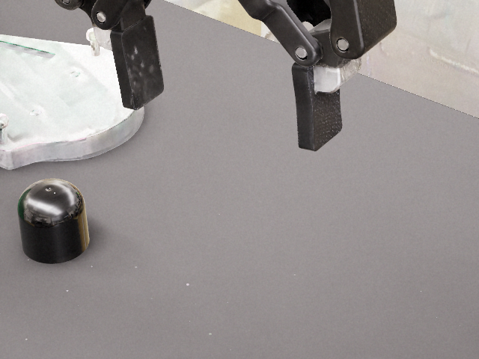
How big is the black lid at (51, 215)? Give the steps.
Physical size: about 6.6 cm
Opposite edges: (47, 178), (58, 263)
Size in pixels = sqrt((58 - 47)^2 + (263 - 178)^2) = 86 px
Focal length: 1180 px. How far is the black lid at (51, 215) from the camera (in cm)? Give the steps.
Distance from the camera = focal length * physical size / size in pixels = 1180 * 6.6 / 86 = 90.6 cm
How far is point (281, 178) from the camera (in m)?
1.00
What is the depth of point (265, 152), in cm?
103.5
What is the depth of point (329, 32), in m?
0.44
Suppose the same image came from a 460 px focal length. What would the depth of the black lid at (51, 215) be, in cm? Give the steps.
Distance from the camera = focal length * physical size / size in pixels = 460 * 6.6 / 86 = 35.3 cm
